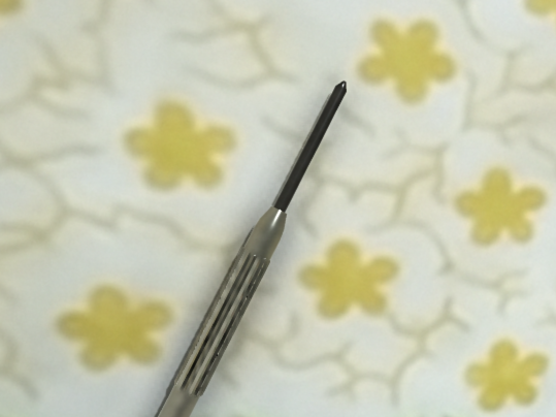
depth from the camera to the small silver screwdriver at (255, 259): 134 millimeters
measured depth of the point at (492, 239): 149 millimeters
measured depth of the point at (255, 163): 138 millimeters
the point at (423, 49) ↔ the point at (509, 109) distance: 22 millimeters
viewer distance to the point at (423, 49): 141 millimeters
